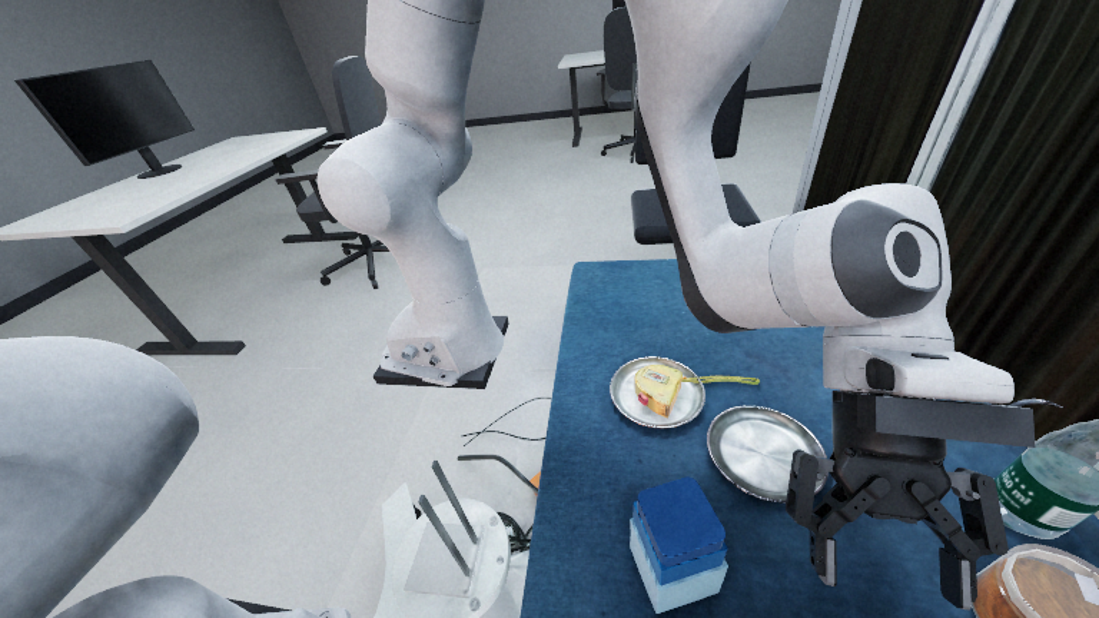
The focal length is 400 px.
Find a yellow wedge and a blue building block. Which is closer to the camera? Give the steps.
Yellow wedge: pixel (653, 379), depth ≈ 59.6 cm
Blue building block: pixel (680, 532), depth ≈ 34.6 cm
Depths: 34.6 < 59.6
Closer to the camera: blue building block
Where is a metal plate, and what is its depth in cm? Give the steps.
Location: (686, 399)
Endpoints: (609, 391), (705, 391)
Apparent span = 705 − 609 = 96 px
True span ≈ 14.1 cm
Distance from the camera = focal length × true span ÷ apparent span = 400 × 14.1 ÷ 96 = 58.8 cm
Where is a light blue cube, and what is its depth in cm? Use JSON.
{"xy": [706, 587], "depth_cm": 38.8}
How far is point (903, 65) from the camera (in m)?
0.795
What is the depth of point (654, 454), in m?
0.541
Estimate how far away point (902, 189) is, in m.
0.330
